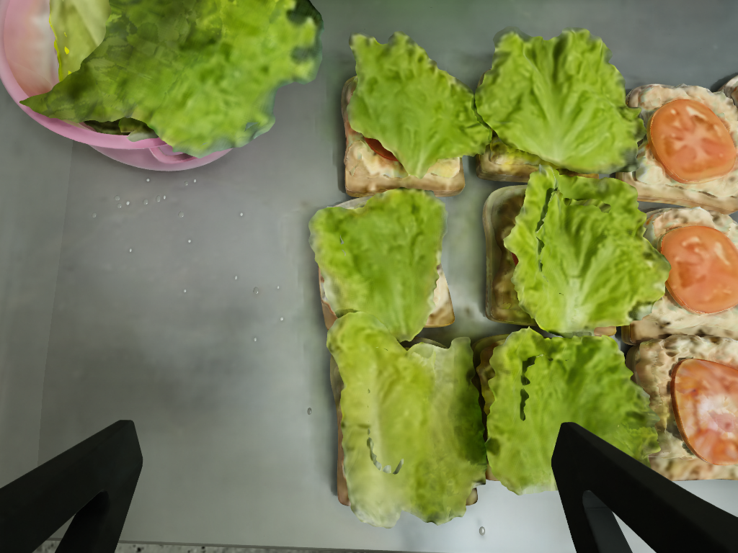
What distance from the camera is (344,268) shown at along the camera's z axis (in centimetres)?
27.9

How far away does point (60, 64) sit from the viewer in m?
0.294

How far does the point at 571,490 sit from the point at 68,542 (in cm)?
10.5

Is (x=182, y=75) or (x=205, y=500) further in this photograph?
(x=205, y=500)

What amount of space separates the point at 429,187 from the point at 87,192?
0.246 m

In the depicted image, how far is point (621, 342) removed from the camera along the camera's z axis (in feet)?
1.050

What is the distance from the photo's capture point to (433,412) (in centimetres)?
26.5

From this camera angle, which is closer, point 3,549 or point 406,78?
point 3,549

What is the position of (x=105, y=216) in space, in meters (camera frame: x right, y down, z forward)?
(-0.188, -0.043, 0.324)

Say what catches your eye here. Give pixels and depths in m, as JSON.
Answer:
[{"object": "tomato slice", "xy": [688, 140], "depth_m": 0.327}]

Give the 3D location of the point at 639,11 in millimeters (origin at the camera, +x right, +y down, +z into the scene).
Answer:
(226, -221, 380)

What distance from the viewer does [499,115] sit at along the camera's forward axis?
31.6 centimetres

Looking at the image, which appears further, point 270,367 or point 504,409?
point 270,367

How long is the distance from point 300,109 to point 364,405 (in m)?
0.226

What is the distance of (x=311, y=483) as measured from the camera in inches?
11.50

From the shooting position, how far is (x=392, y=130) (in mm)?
298

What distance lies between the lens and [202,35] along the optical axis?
0.240 m

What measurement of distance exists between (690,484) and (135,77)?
41.8cm
